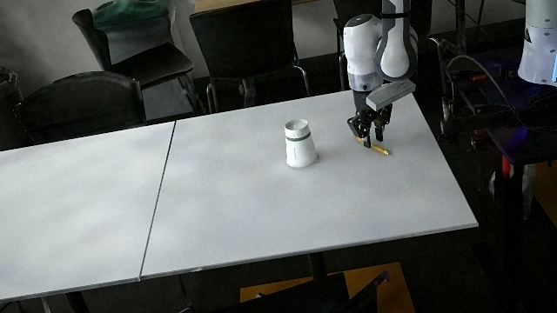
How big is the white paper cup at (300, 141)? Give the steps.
True span ≈ 13.1 cm
Endpoints: (300, 119), (302, 167)
Span in the image = √((302 − 300)² + (167 − 119)²) = 48 px
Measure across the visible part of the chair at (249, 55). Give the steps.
True span ≈ 42.0 cm
Endpoints: (206, 64), (294, 46)
Span in the image = √((294 − 206)² + (64 − 46)²) = 90 px
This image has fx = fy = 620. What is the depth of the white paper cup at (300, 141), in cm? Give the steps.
Depth = focal length × true span ÷ span in the image = 620 × 13.1 ÷ 48 = 169.2 cm
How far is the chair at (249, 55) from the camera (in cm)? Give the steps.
Depth = focal length × true span ÷ span in the image = 620 × 42.0 ÷ 90 = 289.3 cm
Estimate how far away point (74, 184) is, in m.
1.81
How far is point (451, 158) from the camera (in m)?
2.88
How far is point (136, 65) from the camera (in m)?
3.35
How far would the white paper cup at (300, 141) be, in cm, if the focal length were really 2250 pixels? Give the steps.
Depth = focal length × true span ÷ span in the image = 2250 × 13.1 ÷ 48 = 614.1 cm
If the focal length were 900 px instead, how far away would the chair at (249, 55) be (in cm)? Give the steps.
Depth = focal length × true span ÷ span in the image = 900 × 42.0 ÷ 90 = 420.0 cm
